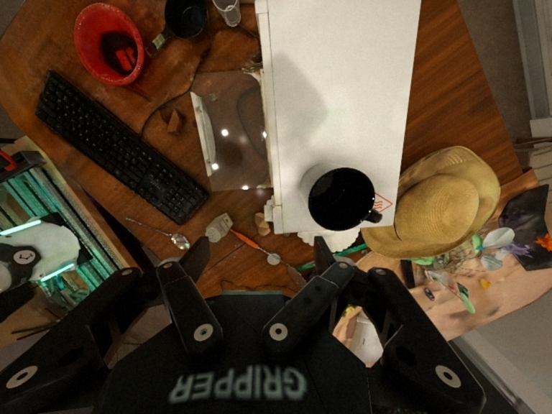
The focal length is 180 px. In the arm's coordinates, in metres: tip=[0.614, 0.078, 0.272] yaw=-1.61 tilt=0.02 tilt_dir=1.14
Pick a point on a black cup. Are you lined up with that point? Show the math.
Black cup: pixel (341, 188)
Going straight down, the gripper lands at: (274, 180)
Error right in the image ≈ 0.122 m
Error up in the image ≈ 0.014 m, ignoring height (the point only appears below the landing spot because of the viewpoint)
Image right, in the arm's axes = (cos(yaw), sin(yaw)) = (cos(-1.61), sin(-1.61)) = (-0.039, -0.999)
Image up, in the arm's axes = (-sin(yaw), cos(yaw)) = (0.999, -0.039)
Move = error right × image right + error up × image up = 0.122 × (-0.039, -0.999) + 0.014 × (0.999, -0.039) = (0.009, -0.122) m
New position = tip + move = (0.614, 0.078) + (0.009, -0.122) = (0.623, -0.044) m
Distance to move = √(0.009² + (-0.122)²) = 0.122 m
Lined up (within 0.02 m)? 0.122 ≥ 0.02, so no
